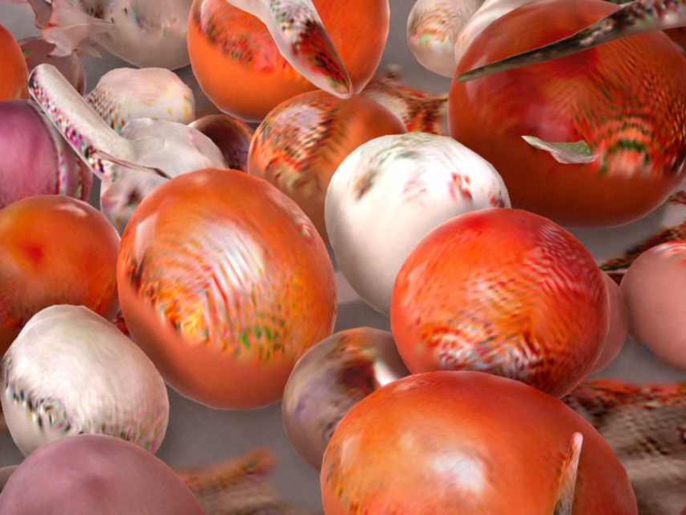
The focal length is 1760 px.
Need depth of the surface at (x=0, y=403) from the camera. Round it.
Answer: 15 in
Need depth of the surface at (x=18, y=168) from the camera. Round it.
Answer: 16 in
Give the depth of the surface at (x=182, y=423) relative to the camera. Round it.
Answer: 14 in
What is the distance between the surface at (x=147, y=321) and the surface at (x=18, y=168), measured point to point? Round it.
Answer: 3 in
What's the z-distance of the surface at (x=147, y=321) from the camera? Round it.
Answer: 14 in
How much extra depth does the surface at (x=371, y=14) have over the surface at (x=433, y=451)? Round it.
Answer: 6 in
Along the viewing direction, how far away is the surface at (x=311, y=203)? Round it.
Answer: 16 in
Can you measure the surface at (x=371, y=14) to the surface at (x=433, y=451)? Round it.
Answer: 7 in
